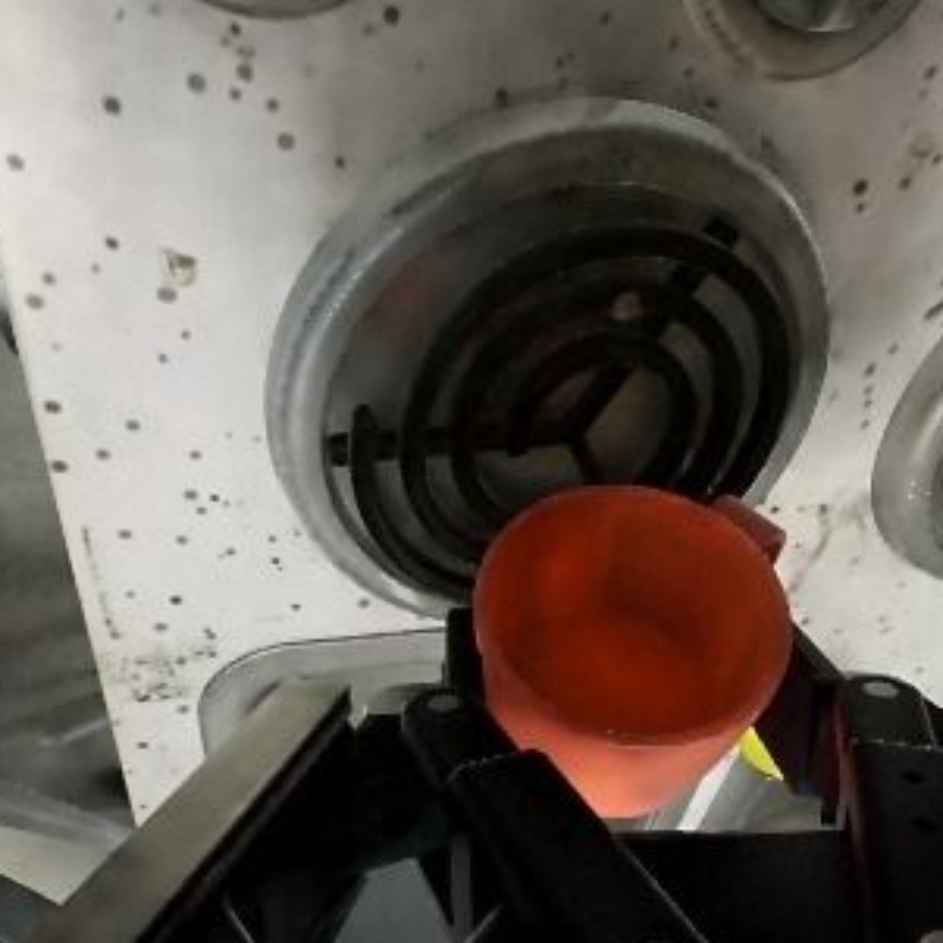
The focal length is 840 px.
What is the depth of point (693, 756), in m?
0.135
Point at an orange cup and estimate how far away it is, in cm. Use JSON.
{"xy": [640, 700], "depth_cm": 17.7}
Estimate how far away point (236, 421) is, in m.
0.184
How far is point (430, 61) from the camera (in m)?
0.147
